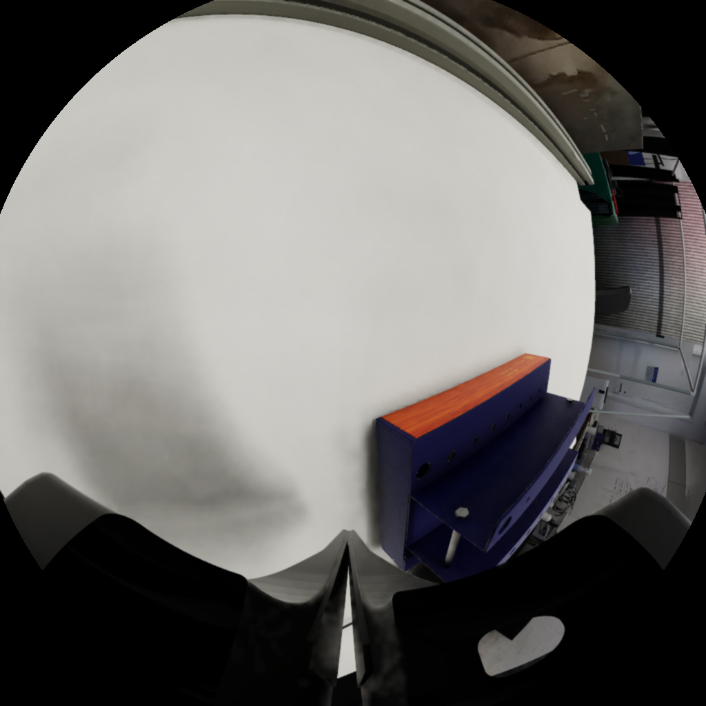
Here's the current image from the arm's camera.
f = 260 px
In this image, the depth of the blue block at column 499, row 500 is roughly 4.0 inches.
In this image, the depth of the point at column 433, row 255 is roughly 5.5 inches.
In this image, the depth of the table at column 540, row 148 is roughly 8.8 inches.
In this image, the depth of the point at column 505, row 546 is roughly 4.4 inches.
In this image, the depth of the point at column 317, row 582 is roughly 1.5 inches.
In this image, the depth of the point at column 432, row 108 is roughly 4.8 inches.
